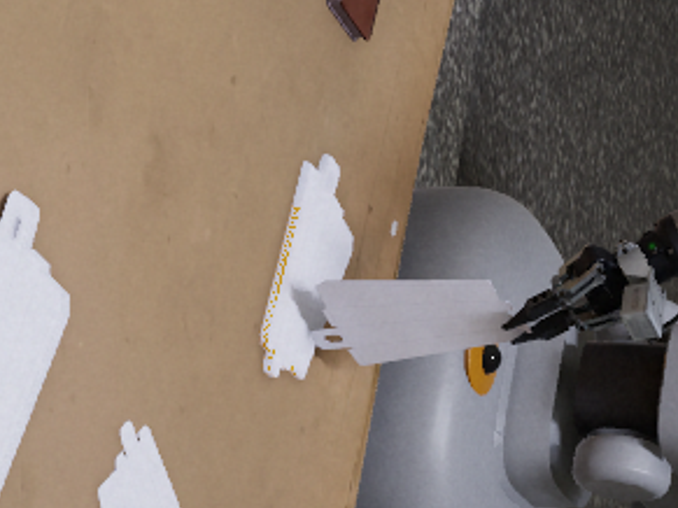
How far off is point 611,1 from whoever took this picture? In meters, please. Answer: 3.33 m.
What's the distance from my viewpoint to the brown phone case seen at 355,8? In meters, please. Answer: 1.82 m.
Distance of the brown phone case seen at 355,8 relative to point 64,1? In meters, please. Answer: 0.52 m.
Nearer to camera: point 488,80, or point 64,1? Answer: Point 64,1.
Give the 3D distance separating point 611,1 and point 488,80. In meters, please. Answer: 0.72 m.
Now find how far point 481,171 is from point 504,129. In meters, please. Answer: 0.13 m.
